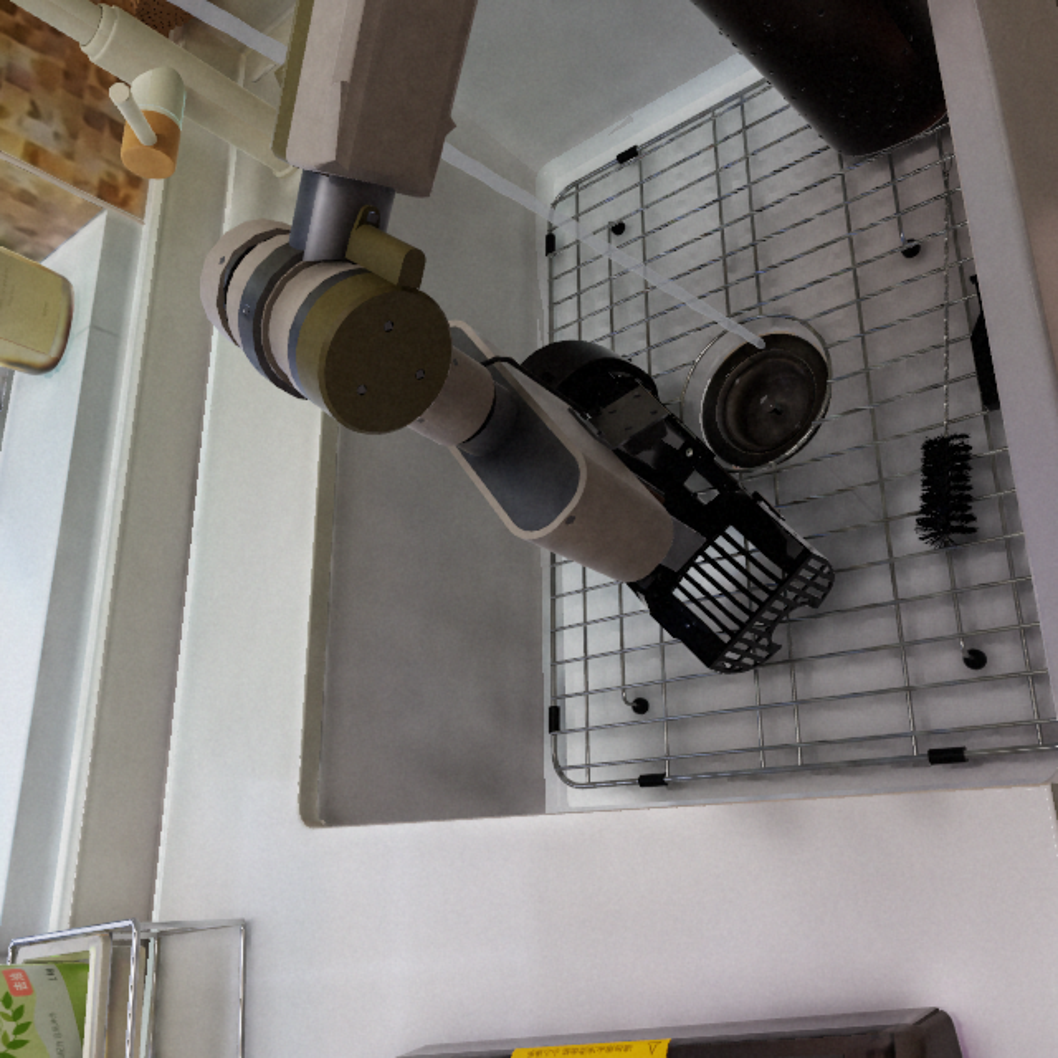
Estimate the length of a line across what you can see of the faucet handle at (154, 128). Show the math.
Physical span ≈ 3.7 cm
Endpoints: (124, 134), (176, 124)
Apparent span = √((176 - 124)² + (134 - 124)²) = 53 px
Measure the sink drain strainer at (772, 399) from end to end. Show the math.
Physical span ≈ 7.6 cm
Endpoints: (732, 439), (805, 367)
Apparent span = √((805 - 732)² + (439 - 367)²) = 103 px
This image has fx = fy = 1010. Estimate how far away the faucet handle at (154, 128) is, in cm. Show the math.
Depth = focal length × physical span / apparent span = 1010 × 3.7 / 53 = 70.5 cm
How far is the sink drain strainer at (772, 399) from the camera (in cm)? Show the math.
Depth = focal length × physical span / apparent span = 1010 × 7.6 / 103 = 74.5 cm
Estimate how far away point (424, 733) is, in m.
0.71
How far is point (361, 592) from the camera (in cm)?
69.8
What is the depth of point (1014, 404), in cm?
40.7
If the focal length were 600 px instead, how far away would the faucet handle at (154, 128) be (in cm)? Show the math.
Depth = focal length × physical span / apparent span = 600 × 3.7 / 53 = 41.9 cm
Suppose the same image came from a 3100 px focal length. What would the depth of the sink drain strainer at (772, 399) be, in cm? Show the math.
Depth = focal length × physical span / apparent span = 3100 × 7.6 / 103 = 228.7 cm
